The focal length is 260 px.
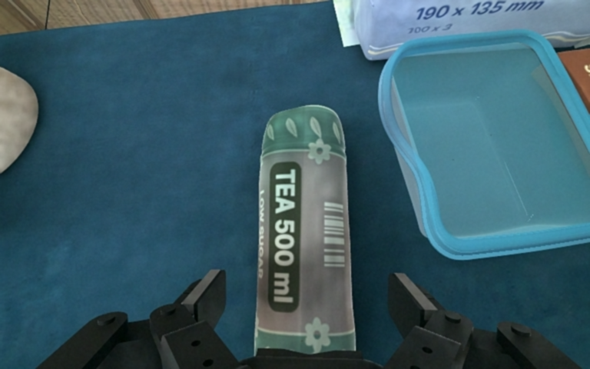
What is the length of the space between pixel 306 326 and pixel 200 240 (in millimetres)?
107

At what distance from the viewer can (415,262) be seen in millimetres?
195

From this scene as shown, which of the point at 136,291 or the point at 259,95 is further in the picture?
the point at 259,95

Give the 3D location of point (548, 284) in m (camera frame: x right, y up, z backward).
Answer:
(0.180, -0.071, -0.188)

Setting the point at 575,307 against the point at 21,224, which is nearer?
the point at 575,307

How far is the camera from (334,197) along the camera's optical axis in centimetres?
16.0

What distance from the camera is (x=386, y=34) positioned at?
0.211 meters

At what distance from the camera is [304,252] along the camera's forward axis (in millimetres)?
148

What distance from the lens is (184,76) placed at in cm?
25.0

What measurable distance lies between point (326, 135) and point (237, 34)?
172 millimetres

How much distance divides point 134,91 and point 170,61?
44mm

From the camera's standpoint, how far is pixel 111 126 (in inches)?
9.30

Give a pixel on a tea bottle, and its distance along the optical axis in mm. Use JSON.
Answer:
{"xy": [322, 273], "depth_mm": 146}

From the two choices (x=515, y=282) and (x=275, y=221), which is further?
(x=515, y=282)

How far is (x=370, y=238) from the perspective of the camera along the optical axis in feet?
0.658

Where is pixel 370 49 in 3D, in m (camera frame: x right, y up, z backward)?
(0.067, 0.119, -0.233)

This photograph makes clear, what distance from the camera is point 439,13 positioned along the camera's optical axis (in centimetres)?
19.1

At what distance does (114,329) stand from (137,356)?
0.012 meters
